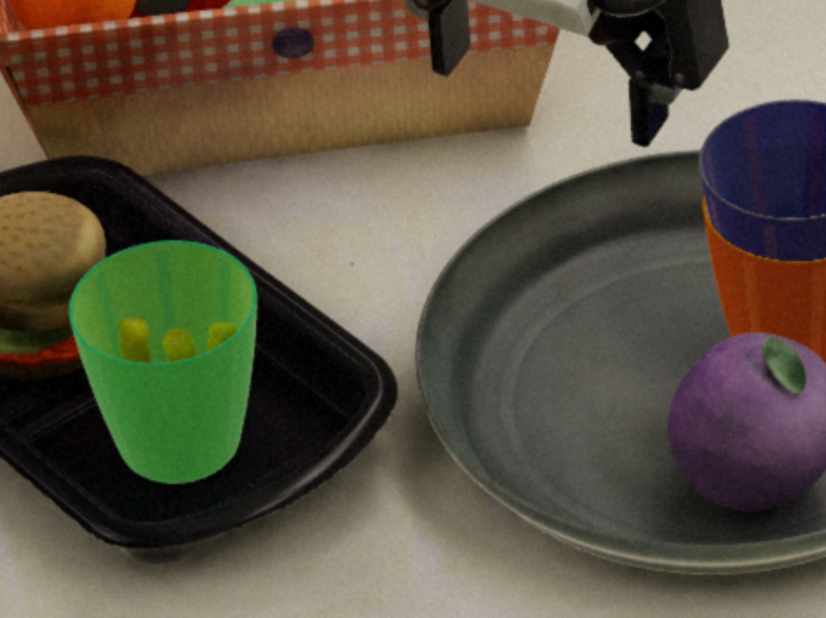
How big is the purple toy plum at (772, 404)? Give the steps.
True size: about 7.6 cm
Edge pixels: (691, 486), (820, 357)
Size in pixels = sqrt((820 - 691)^2 + (486 - 357)^2) = 182 px
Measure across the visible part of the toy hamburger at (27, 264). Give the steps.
True size: about 8.1 cm
Edge pixels: (27, 191), (27, 379)
Size in pixels = 379 - 191 = 188 px
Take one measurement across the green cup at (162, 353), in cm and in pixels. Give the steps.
True size: about 10.0 cm
Edge pixels: (162, 241), (162, 481)
Size in pixels = 481 - 241 = 240 px
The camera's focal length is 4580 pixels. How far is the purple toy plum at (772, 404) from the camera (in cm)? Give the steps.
Depth = focal length * true size / size in pixels = 4580 * 7.6 / 182 = 191.3 cm
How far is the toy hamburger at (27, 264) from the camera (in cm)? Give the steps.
Depth = focal length * true size / size in pixels = 4580 * 8.1 / 188 = 197.3 cm
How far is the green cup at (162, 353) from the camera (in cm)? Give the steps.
Depth = focal length * true size / size in pixels = 4580 * 10.0 / 240 = 190.8 cm
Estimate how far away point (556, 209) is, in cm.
200.5
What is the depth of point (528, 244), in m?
2.00
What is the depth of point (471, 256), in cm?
197.7
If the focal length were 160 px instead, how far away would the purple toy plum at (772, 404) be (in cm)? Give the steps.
Depth = focal length * true size / size in pixels = 160 * 7.6 / 182 = 6.7 cm
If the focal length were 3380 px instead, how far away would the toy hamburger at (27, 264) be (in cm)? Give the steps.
Depth = focal length * true size / size in pixels = 3380 * 8.1 / 188 = 145.6 cm
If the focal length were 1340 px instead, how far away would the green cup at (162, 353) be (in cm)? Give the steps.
Depth = focal length * true size / size in pixels = 1340 * 10.0 / 240 = 55.8 cm
